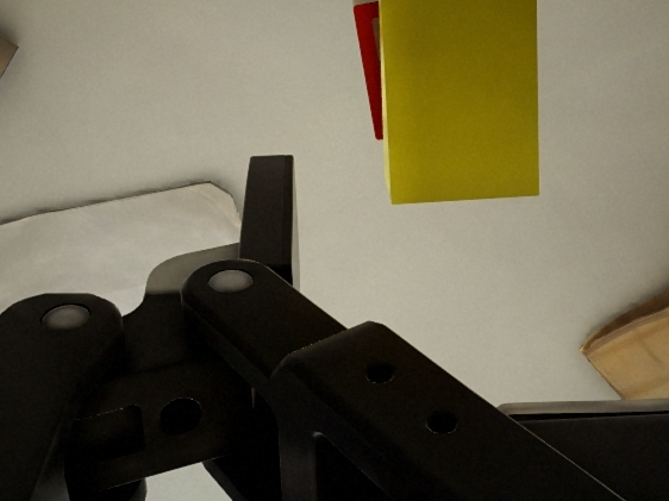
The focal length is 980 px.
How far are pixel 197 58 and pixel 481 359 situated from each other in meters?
0.191

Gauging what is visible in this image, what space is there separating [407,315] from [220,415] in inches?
12.64

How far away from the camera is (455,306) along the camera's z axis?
431 mm

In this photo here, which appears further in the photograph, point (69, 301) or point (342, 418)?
point (69, 301)

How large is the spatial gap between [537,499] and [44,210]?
13.76 inches

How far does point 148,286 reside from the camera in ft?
0.411

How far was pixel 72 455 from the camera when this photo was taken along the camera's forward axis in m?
0.114

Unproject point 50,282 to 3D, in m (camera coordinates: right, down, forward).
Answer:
(-0.120, 0.014, 0.412)

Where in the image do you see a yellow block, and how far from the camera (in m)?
(430, 93), 0.186 m

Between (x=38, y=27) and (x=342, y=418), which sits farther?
(x=38, y=27)

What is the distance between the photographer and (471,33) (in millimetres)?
183

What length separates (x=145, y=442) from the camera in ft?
0.373

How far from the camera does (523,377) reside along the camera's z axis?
457 millimetres

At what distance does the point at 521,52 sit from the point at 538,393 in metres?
0.305

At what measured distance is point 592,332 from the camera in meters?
0.442

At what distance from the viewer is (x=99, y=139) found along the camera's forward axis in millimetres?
379

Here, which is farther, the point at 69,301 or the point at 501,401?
the point at 501,401

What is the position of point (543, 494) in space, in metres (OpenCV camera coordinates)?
(0.016, 0.019, 0.076)
